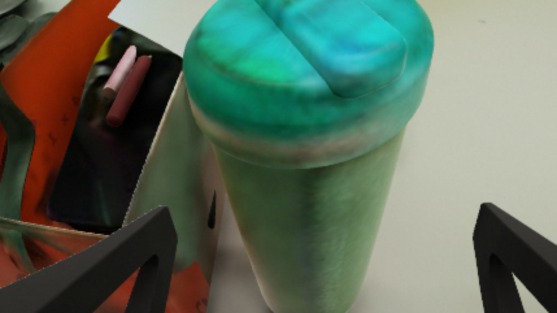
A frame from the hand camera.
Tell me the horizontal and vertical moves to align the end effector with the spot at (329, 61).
right: 0.3 centimetres, then up: 4.6 centimetres

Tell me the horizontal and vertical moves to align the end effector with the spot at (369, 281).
right: 2.4 centimetres, then down: 12.9 centimetres

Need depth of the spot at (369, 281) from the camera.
about 25.1 centimetres

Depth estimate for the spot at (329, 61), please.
about 9.9 centimetres

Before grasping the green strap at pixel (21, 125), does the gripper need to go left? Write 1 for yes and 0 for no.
1

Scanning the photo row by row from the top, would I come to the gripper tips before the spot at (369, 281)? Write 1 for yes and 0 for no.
1

